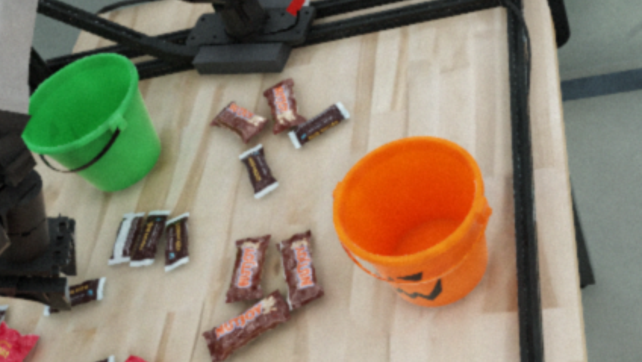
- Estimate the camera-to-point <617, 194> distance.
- 1.922 m
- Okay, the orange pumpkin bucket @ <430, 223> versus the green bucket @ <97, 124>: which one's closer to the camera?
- the orange pumpkin bucket
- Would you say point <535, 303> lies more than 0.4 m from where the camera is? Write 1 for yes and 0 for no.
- 1
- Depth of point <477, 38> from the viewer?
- 1.107 m
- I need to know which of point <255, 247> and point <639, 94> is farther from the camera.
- point <639, 94>
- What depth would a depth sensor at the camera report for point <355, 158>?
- 1.056 m
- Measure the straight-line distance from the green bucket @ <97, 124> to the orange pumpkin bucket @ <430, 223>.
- 0.532 m
